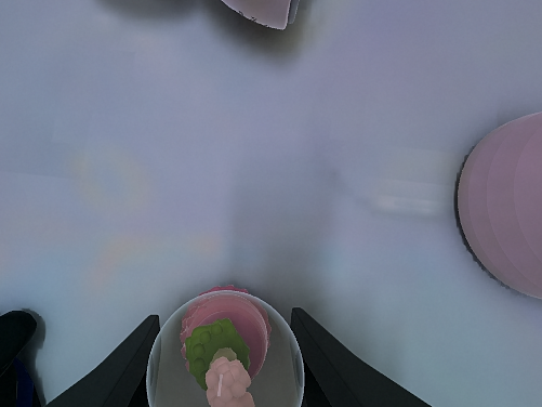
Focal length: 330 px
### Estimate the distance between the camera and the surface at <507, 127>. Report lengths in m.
0.16

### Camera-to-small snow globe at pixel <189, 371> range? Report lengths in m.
0.08

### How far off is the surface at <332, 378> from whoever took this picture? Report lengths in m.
0.07

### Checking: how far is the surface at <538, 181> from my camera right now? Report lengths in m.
0.13

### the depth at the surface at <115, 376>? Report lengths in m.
0.07

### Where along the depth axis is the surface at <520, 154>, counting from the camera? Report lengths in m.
0.14

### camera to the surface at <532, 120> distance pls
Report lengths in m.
0.15

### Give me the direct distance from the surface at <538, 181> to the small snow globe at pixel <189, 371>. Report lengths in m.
0.14

